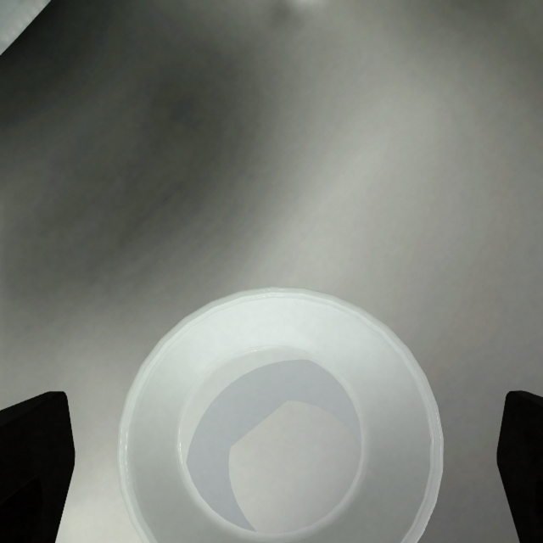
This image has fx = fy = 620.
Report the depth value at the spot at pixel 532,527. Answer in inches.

4

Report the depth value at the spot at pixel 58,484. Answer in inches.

4

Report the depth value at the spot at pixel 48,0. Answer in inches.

4

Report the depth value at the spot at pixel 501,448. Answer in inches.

4

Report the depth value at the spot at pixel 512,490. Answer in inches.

4

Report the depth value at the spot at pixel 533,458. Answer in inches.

4

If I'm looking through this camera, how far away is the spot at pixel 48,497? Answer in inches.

4

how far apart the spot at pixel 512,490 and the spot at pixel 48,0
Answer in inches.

4

